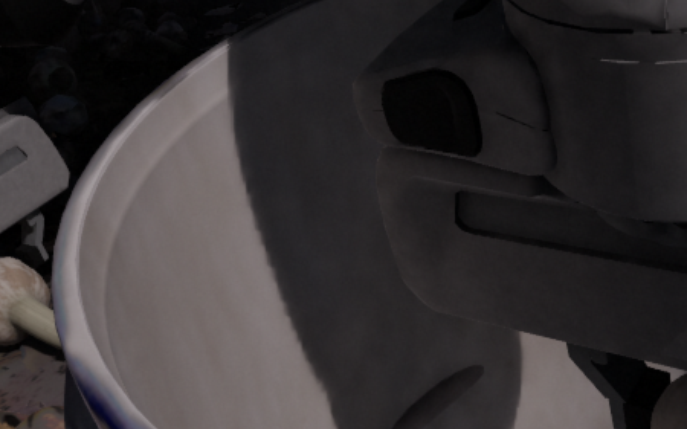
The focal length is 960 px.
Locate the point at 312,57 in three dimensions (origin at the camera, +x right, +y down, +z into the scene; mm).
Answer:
(-9, -50, 312)

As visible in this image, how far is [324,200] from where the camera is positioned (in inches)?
12.94

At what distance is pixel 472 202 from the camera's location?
27.7cm

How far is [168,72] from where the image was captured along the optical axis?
127.5cm

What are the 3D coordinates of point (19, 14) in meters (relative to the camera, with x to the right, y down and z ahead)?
(-0.222, -0.138, 0.712)

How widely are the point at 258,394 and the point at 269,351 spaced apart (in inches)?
0.57

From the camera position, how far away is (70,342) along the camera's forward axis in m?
0.173

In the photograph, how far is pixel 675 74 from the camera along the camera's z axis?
0.593ft

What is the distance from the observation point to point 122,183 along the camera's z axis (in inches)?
9.49

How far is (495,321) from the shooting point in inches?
11.79

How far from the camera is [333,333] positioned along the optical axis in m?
0.342

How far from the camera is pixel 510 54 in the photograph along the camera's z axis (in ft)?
0.685

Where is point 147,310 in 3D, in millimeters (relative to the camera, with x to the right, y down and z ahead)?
(-46, 23, 240)
